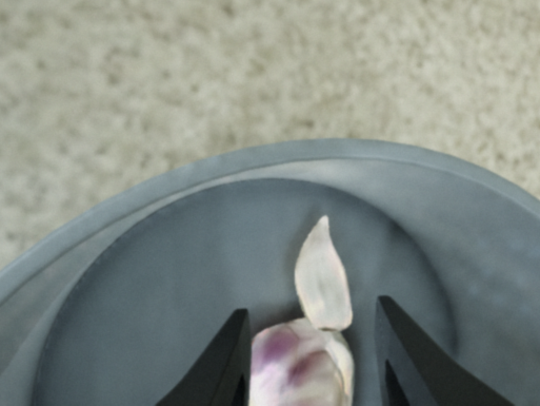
Is the point at (141, 18) on the left or right of the gripper as seen in the photo?
1. left
2. right
1
Is the point at (141, 18) higher or lower than the gripper's aim point in the wrist camera, and by what distance?
1. 6.1cm up
2. 6.1cm down
1
How far away from the viewer does the large white garlic peel at (313, 264) sit?
1. 8.0cm
2. 70.0cm
3. 16.5cm
4. 33.9cm
3
In the robot's wrist image, does the tool tip move up or down to aim at the point at (486, 51)?
1. down
2. up
2
